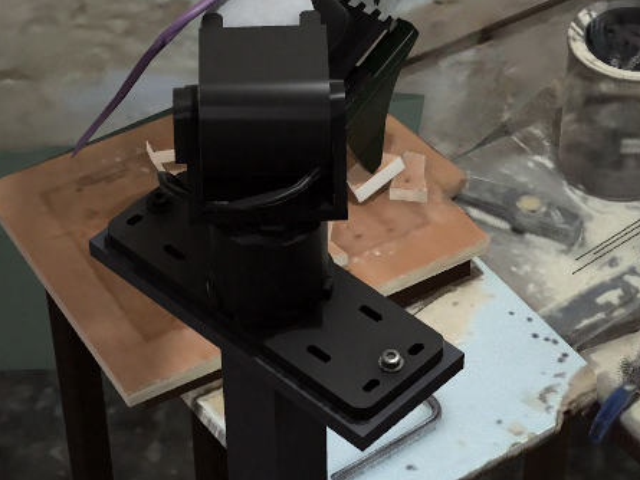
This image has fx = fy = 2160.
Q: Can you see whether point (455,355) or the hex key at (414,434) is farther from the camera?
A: hex key at (414,434)
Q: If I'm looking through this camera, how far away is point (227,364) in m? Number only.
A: 1.21
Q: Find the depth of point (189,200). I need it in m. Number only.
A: 1.11
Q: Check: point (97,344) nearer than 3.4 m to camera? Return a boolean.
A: true
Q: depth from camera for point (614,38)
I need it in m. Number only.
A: 1.81
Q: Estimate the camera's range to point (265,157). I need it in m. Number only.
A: 1.09
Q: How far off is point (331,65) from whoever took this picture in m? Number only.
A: 1.62
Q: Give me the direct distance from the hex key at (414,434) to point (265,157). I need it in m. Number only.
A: 0.53
